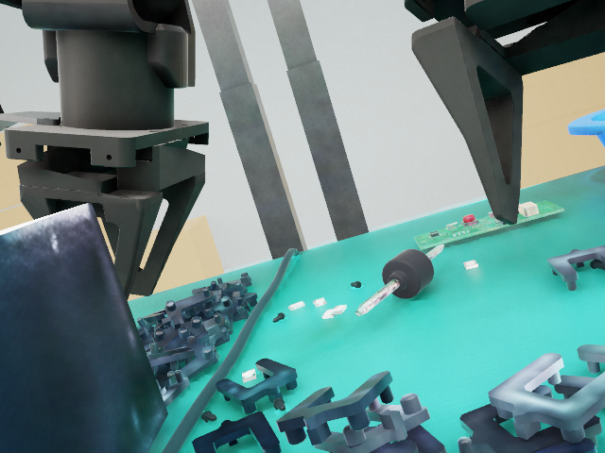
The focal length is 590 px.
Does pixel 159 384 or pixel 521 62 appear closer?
pixel 159 384

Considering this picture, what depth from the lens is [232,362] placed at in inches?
9.16

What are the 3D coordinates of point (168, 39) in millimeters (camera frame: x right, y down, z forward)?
(-63, -88, 276)

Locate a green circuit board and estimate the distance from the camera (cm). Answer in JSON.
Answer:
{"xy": [476, 226], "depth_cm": 31.9}

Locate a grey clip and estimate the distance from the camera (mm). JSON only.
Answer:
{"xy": [604, 387], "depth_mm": 129}

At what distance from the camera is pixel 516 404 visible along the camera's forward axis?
132 millimetres

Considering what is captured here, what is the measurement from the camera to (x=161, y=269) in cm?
34.0

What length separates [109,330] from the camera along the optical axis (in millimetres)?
175

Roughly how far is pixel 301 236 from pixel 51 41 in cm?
58.8

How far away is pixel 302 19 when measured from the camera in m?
0.77

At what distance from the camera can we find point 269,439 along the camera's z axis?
0.16 meters

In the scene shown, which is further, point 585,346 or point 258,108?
point 258,108

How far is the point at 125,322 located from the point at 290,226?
63.2 cm

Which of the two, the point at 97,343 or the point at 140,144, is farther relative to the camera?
the point at 140,144

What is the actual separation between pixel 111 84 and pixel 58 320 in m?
0.15

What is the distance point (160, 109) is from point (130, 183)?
0.04m

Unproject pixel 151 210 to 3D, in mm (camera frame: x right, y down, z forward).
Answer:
(-72, -7, 278)

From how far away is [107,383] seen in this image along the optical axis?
0.540 ft

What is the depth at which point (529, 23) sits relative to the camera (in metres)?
0.27
